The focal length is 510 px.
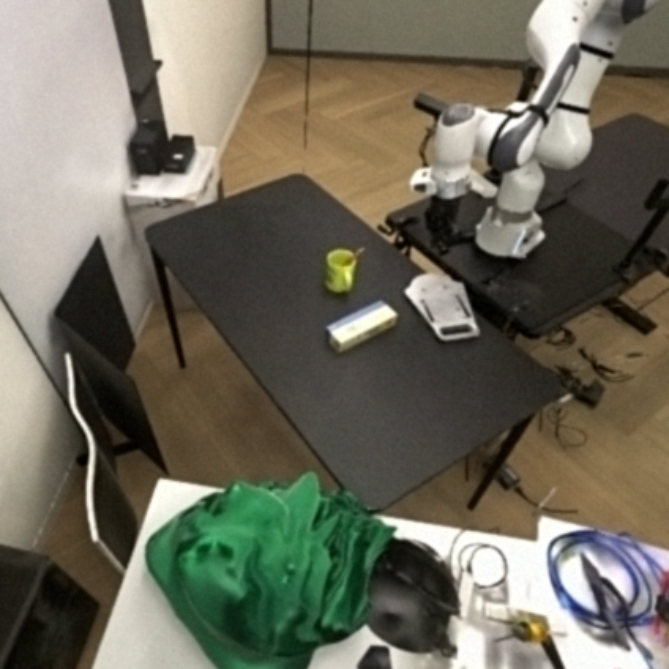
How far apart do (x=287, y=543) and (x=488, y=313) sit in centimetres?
142.6

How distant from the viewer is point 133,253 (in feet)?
7.562

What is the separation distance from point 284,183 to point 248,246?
0.408m

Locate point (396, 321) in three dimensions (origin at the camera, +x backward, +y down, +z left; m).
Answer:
(-1.573, -0.012, -0.147)

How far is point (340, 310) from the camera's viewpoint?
1.584 meters

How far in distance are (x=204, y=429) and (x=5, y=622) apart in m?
1.086

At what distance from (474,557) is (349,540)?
0.307 meters

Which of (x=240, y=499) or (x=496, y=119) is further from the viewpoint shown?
(x=496, y=119)

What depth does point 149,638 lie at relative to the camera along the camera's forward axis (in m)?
0.897

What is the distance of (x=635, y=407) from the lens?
7.955 feet

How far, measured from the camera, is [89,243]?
1894 mm

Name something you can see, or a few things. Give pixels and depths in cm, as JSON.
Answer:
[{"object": "silver metal plate", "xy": [434, 300], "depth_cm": 162.0}, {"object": "green cloth", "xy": [239, 579], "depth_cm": 79.0}]

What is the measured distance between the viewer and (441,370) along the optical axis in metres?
1.453

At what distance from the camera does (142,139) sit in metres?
2.167

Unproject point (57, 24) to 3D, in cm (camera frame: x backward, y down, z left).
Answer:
(-163.6, -94.1, 90.8)

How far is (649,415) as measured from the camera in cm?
240.1
